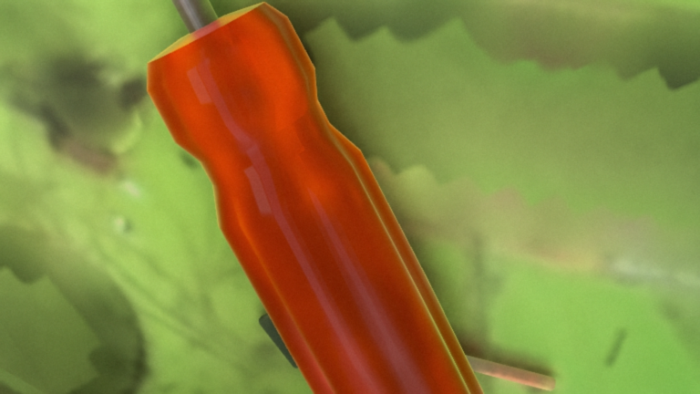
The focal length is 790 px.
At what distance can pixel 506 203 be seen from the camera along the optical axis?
16.9 cm

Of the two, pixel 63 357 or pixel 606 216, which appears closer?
pixel 606 216

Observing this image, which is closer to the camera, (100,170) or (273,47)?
(273,47)

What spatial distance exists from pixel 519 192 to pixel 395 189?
0.026 meters

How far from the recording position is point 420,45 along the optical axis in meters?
0.158

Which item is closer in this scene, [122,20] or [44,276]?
[122,20]

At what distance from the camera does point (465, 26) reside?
0.156 m

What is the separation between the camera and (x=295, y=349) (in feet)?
0.511

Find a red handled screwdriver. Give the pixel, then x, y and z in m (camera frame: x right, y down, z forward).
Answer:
(324, 209), at (-0.005, 0.002, 0.141)

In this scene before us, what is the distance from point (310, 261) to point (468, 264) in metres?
0.047

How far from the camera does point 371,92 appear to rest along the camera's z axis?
163 mm

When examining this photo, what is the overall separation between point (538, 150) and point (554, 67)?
0.057 ft

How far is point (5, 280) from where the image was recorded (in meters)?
0.187

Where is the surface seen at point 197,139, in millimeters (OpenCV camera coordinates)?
(-27, -10, 139)

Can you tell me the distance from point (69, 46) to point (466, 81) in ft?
0.272

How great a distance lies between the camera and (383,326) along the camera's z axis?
0.487 feet

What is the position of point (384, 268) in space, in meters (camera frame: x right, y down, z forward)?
(0.006, 0.013, 0.147)

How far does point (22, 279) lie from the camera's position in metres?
0.187
